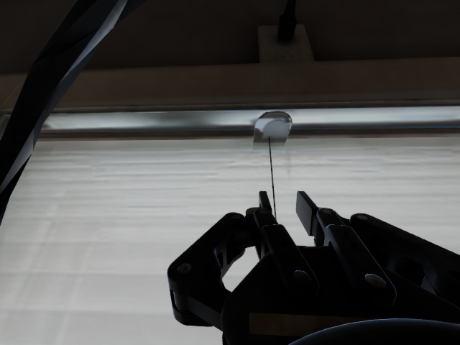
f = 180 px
Prompt: What's the lateral misalignment of pixel 160,137 relative to the jaws? Roughly is fine.
Response: About 15 centimetres to the left.

Prompt: Alignment to pixel 397,100, two components please: lateral and vertical. Roughly is fine.
Response: Needs 14 centimetres to the right and 9 centimetres up to point at pixel 397,100.

Prompt: Find the offset of pixel 267,93 from the fingertip point, expressed in the gripper frame. Roughly is fine.
Response: About 1 centimetre to the left, 10 centimetres up and 9 centimetres forward.

Prompt: need the TCP aimed at pixel 160,137, camera frame up or down?
Response: Up, in its own frame.

